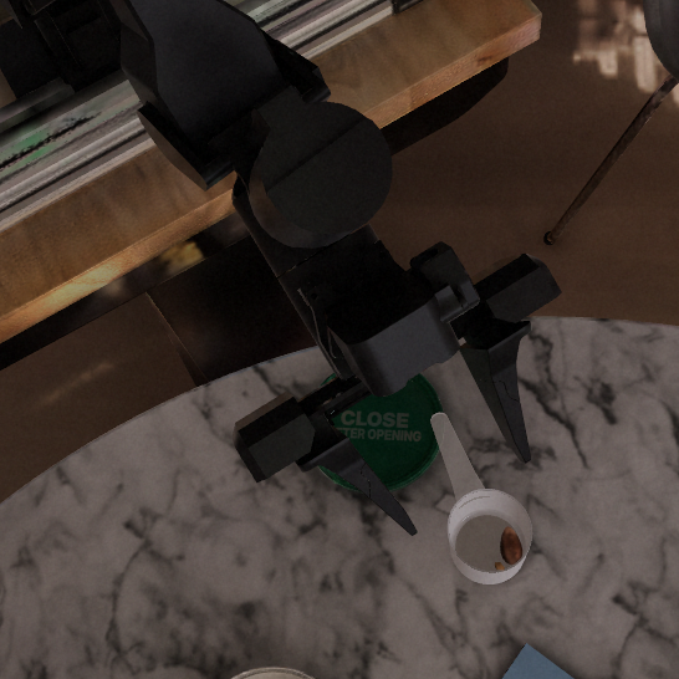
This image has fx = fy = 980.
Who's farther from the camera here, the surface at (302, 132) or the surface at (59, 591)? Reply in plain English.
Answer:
the surface at (59, 591)
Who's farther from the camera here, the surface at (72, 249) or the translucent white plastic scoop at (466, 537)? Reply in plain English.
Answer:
the surface at (72, 249)
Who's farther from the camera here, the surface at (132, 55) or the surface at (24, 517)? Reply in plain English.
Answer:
the surface at (24, 517)
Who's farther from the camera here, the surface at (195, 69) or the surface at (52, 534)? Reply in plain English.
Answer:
the surface at (52, 534)
